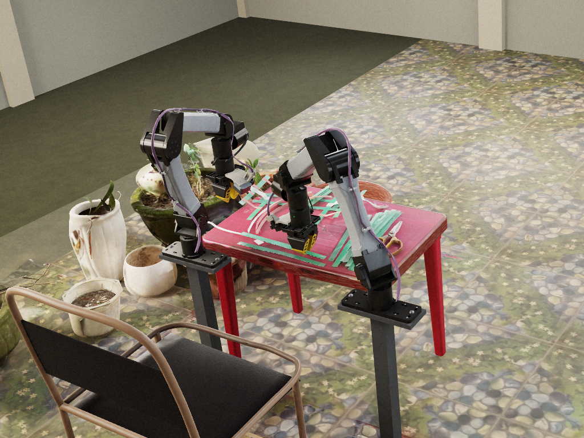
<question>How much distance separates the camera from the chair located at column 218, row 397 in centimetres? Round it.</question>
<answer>About 234 centimeters.</answer>
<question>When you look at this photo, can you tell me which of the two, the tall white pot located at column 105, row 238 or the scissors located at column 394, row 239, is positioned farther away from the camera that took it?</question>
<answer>The tall white pot.</answer>
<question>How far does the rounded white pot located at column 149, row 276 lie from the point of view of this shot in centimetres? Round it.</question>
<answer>About 336 centimeters.</answer>
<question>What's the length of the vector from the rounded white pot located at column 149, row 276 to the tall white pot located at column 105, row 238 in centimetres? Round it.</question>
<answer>About 23 centimeters.</answer>
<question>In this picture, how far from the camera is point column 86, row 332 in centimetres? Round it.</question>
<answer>About 319 centimeters.</answer>
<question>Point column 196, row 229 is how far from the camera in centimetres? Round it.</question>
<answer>About 254 centimeters.</answer>
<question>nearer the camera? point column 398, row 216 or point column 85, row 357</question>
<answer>Point column 85, row 357.</answer>
